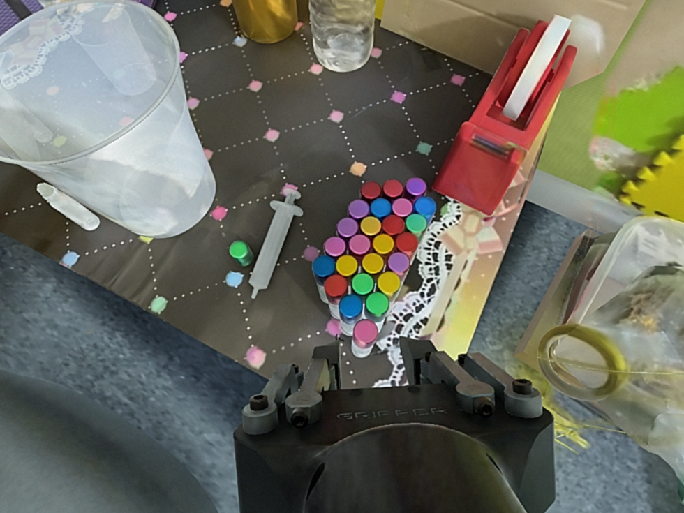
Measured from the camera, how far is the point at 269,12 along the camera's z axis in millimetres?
424

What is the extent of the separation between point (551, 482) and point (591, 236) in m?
0.59

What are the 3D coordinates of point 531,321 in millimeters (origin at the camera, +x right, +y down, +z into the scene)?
(280, 96, 586)

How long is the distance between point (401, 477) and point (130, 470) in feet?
1.29

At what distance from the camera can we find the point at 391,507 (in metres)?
0.07

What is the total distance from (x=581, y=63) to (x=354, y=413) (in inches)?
16.72

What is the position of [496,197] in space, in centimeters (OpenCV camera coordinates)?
(13.5, -5.1, 34.6)

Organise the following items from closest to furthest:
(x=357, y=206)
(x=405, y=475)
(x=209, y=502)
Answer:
(x=405, y=475) < (x=357, y=206) < (x=209, y=502)

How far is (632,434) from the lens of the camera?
379 millimetres

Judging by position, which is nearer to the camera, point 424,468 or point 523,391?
point 424,468

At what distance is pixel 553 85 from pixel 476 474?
0.36 meters

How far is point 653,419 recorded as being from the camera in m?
0.38

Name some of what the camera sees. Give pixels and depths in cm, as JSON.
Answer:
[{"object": "clear water bottle", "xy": [353, 7], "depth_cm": 36.8}, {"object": "clear plastic syringe", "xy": [269, 262], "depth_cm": 34.7}, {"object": "clear plastic measuring jug", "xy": [119, 109], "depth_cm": 34.9}, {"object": "translucent yellowish roll", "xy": [583, 396], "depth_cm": 38.9}, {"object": "red tape dispenser", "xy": [474, 167], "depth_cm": 33.4}]

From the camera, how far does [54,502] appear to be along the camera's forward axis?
0.30 m

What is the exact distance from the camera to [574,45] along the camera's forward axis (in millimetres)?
379

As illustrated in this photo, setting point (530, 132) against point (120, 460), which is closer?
point (530, 132)

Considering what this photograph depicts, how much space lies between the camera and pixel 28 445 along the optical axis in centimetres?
33.1

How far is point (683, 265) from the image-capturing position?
472 mm
